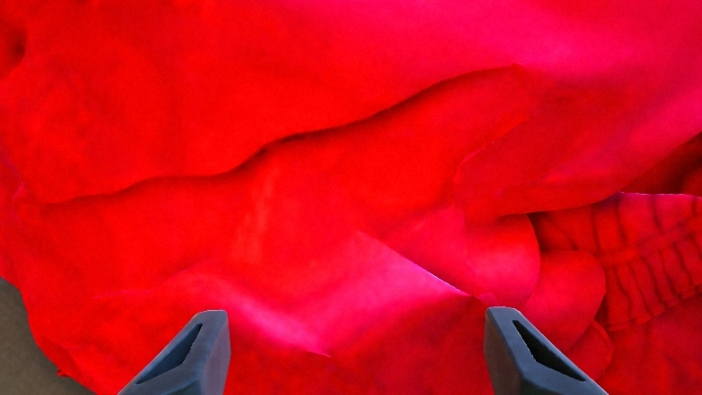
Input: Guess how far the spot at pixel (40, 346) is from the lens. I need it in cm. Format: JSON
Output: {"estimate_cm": 17.3}
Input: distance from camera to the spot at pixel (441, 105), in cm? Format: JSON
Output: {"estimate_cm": 13.2}
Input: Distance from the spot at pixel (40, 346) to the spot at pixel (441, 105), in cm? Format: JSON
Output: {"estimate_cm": 11.9}
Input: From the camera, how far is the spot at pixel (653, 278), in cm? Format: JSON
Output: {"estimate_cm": 14.4}
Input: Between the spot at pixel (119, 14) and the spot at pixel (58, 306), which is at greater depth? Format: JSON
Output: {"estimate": "spot at pixel (58, 306)"}
